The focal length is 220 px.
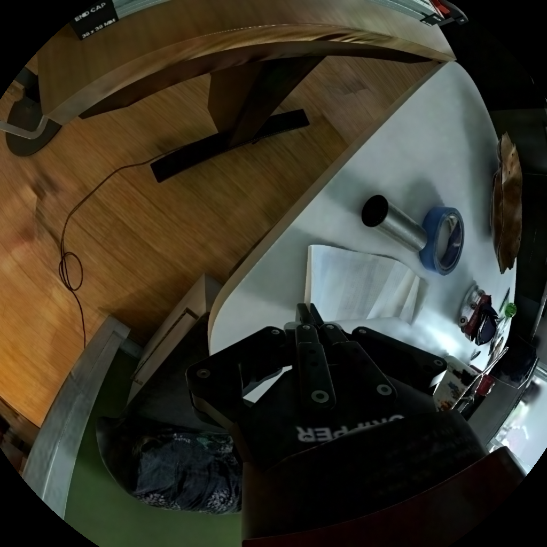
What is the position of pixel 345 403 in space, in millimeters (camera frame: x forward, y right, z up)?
(70, 26, -48)

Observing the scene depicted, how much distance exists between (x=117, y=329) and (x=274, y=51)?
3.312ft

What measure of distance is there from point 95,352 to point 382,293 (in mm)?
855

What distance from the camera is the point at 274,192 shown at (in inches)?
34.76

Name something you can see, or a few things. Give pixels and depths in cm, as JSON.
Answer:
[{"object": "silver cylindrical container", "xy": [377, 218], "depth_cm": 18.7}, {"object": "black patterned cloth", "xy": [159, 458], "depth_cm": 31.8}, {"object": "white paper strip", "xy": [392, 285], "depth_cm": 24.8}, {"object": "blue tape ring", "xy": [452, 218], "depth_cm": 24.1}]

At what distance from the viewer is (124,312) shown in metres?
0.81

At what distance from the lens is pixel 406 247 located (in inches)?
8.56

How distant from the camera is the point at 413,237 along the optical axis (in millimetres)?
201

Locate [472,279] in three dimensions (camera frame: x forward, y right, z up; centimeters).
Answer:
(33.7, 41.7, -1.3)

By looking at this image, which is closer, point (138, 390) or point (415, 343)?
point (415, 343)

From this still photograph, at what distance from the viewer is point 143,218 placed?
29.27 inches

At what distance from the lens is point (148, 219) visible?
0.75 meters

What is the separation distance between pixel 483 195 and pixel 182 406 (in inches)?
32.74

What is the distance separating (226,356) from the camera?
0.09 meters

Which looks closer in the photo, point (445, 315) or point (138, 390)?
point (445, 315)

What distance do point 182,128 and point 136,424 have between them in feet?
3.23

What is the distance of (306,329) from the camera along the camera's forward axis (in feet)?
0.39

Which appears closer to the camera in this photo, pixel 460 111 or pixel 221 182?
pixel 460 111
